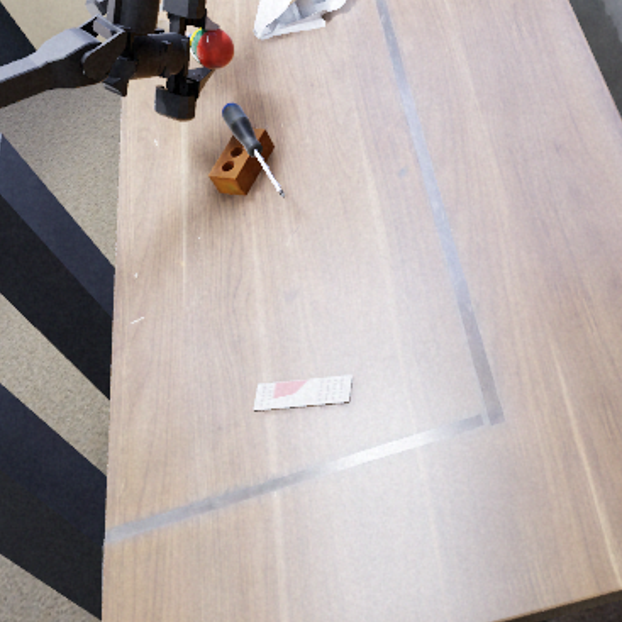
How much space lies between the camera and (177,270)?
145.0cm

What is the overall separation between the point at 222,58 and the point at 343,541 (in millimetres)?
760

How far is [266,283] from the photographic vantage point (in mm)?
1369

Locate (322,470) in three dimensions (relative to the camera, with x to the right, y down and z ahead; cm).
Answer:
(1.4, 18.1, 116.2)

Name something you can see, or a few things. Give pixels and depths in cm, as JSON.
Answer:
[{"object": "flat white rectangular strip", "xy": [299, 394], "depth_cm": 123.3}]

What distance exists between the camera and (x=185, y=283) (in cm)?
142.7

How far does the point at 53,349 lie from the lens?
108.73 inches

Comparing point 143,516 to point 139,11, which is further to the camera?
point 139,11

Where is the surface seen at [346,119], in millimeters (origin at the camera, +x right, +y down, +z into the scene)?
(53, -282, 1507)

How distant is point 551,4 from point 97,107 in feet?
7.07

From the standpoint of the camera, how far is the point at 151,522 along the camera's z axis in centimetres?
120.9

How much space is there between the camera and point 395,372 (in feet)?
3.95

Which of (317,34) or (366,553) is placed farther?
(317,34)

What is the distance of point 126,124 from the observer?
170.3cm

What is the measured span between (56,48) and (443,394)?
66.0cm

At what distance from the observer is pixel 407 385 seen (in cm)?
118.6

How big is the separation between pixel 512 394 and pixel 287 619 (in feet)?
1.13

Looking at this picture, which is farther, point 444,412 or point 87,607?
point 87,607
